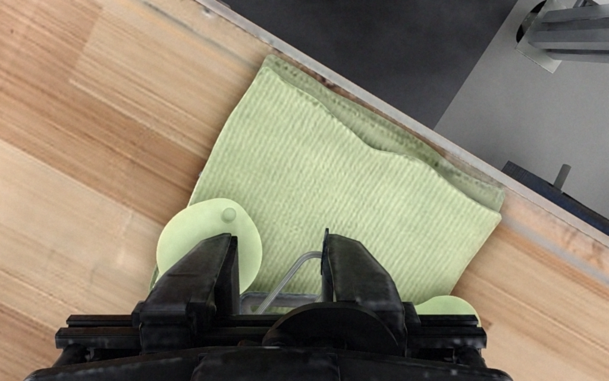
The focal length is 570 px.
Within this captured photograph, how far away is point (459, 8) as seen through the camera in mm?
708

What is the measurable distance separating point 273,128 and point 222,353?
0.103 meters

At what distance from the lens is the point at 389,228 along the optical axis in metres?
0.212

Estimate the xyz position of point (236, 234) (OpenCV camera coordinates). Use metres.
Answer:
(-0.021, 0.013, 0.175)

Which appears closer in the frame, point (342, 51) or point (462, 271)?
point (462, 271)

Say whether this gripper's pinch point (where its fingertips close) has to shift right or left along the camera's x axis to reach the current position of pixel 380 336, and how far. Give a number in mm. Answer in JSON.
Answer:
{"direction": "right", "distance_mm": 23}

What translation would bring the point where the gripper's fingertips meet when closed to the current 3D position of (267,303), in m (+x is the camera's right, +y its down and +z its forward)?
(-0.005, 0.015, 0.017)

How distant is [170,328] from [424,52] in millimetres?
657

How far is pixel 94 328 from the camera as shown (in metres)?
0.132

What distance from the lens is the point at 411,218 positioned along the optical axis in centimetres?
21.2

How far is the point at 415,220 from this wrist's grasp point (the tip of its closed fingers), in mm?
61

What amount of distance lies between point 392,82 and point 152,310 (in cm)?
64.3

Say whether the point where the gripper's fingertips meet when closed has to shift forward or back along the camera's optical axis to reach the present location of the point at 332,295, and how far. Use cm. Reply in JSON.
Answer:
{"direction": "back", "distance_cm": 3.8}

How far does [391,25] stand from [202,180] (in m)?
0.567

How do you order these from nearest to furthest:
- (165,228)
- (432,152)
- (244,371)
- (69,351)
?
(244,371), (69,351), (165,228), (432,152)

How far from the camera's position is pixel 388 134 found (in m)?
0.207

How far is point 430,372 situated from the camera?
11.2cm

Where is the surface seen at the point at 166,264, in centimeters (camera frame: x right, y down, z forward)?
(-4.4, 2.4, 18.2)

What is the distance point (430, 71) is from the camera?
726 mm

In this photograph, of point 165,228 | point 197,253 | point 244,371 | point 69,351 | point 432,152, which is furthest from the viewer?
point 432,152

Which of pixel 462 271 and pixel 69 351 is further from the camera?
pixel 462 271

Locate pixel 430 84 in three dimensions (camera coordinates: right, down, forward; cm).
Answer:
(16.3, -13.7, 73.0)

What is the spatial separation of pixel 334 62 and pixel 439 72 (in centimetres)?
13.5

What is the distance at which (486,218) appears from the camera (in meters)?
0.211

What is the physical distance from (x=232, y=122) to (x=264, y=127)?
0.038 feet

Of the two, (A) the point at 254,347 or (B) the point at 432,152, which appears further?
(B) the point at 432,152

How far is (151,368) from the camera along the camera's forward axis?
11.2cm
